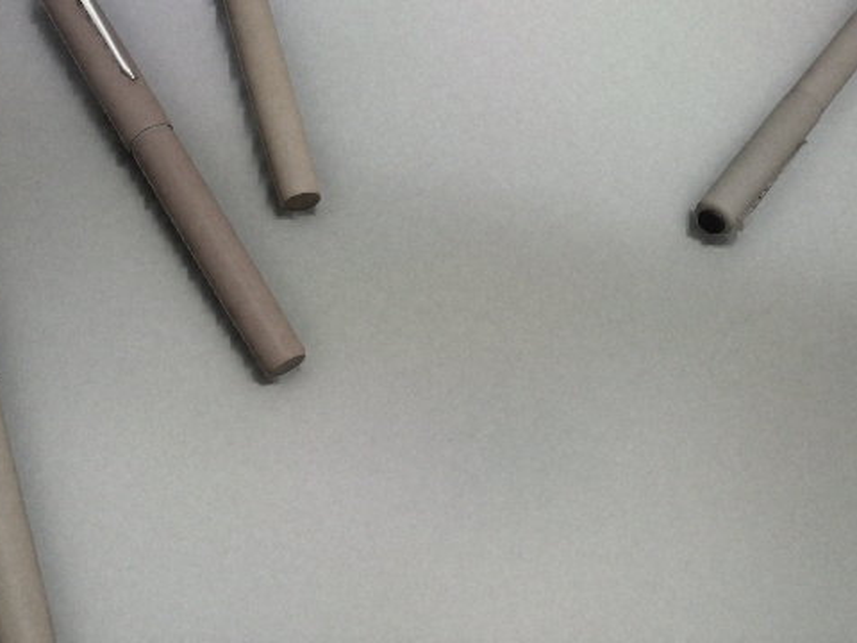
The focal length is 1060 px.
Would you mind estimating how wide the brownish mauve pen at (166, 175) is (inches)?
Answer:
0.5
What's the camera's distance to the beige pen at (288, 177) (inches)?
Answer:
11.7
What's the camera's distance to the brownish mauve pen at (166, 175) (inches)?
Answer:
11.3
What's the overall length of the brownish mauve pen at (166, 175) (inches)?
Answer:
3.1
